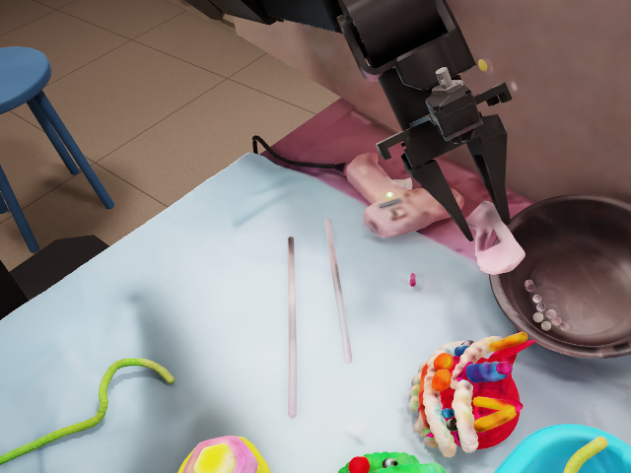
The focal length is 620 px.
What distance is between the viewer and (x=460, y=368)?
43.5 centimetres

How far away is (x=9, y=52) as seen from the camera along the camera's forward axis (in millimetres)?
1631

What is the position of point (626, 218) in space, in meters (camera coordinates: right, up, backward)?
(0.256, 0.015, -0.507)

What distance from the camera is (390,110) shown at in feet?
2.297

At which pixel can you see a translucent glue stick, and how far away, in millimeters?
[330,238], 601 millimeters

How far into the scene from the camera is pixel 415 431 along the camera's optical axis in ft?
1.484

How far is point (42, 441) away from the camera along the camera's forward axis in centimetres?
47.4

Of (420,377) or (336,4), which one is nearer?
(420,377)

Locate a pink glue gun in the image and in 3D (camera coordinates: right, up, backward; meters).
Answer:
(363, 173), at (0.049, 0.065, -0.636)

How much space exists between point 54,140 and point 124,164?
0.223m

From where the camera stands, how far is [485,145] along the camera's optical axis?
446 mm

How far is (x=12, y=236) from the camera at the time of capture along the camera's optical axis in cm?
179.8

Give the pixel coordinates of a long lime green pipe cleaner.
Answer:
[102, 413]

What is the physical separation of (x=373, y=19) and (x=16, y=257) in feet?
5.173

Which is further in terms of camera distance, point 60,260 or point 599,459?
point 60,260

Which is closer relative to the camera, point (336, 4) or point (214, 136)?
point (336, 4)

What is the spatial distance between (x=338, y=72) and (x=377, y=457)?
477 mm

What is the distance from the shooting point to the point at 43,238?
1.774 m

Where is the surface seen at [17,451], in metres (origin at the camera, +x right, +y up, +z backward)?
(-0.229, -0.165, -0.472)

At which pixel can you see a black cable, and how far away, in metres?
[300,163], 0.687 metres

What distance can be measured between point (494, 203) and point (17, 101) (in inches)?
52.70
